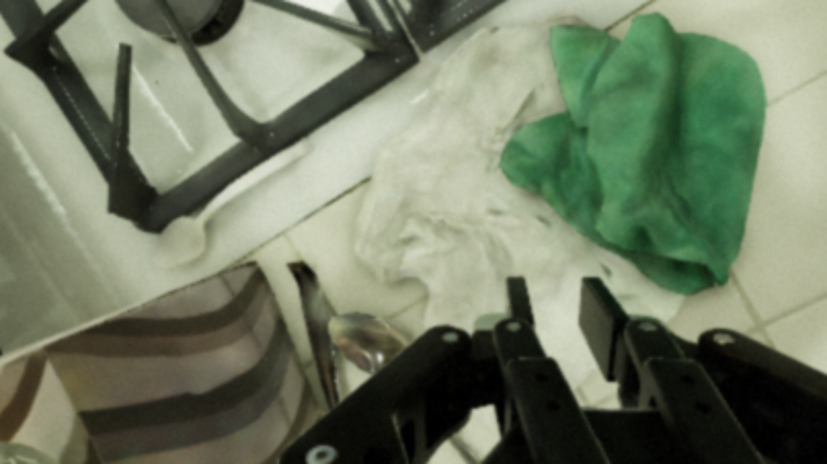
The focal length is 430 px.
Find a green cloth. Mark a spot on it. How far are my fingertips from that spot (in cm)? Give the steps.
Where the fingertips would meet: pixel (553, 299), depth ≈ 16.9 cm
Green cloth: pixel (616, 152), depth ≈ 19.6 cm
Forward = object depth - fingertip depth = 19.6 - 16.9 = 2.7 cm
Right of the fingertips ≈ 3.6 cm
Down from the fingertips ≈ -6.2 cm
Straight-line distance = √(forward² + right² + down²) = √(2.7² + 3.6² + (-6.2)²) = 7.7 cm
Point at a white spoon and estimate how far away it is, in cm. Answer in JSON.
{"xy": [185, 249], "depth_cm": 29.5}
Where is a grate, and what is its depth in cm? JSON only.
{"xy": [392, 56], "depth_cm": 24.9}
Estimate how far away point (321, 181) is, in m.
0.275
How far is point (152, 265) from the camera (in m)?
0.303
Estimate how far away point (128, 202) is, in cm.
27.4
